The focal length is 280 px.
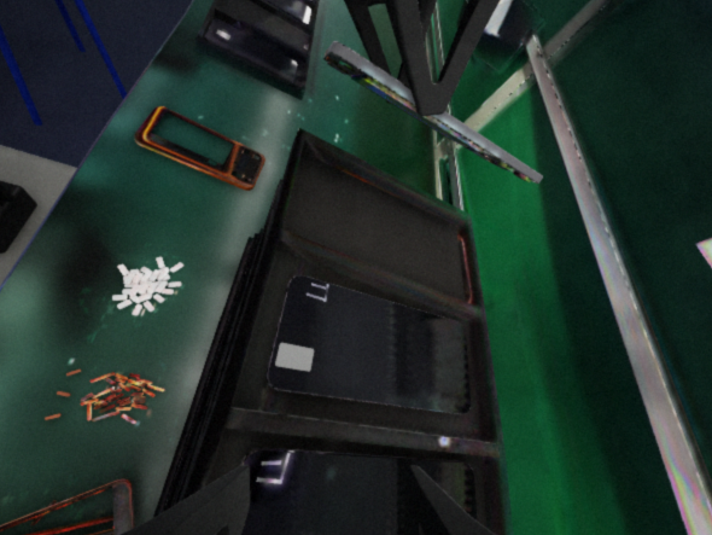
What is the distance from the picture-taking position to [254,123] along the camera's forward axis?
1.649ft

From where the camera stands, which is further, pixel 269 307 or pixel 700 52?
pixel 700 52

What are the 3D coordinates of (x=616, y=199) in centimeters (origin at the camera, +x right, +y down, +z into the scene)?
(38.6, -10.1, 40.4)

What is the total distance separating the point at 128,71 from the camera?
1.229 m

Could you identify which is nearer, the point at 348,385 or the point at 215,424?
the point at 215,424

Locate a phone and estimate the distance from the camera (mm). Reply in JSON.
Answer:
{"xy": [367, 69], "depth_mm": 139}

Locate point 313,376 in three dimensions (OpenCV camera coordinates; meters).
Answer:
(-0.026, 0.067, 0.174)

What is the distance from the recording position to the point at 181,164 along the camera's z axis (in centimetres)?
41.6

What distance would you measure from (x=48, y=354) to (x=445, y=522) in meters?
0.403

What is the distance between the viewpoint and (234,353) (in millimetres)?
152

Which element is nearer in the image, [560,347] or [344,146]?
[560,347]

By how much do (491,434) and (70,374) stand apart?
403 millimetres

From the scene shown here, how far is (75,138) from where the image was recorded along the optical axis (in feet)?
3.429

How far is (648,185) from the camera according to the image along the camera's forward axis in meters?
0.374

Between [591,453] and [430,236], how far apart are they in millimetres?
369

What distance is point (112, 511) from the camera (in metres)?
0.270

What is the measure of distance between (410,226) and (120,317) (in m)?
0.343

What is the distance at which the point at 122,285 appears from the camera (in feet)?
1.094
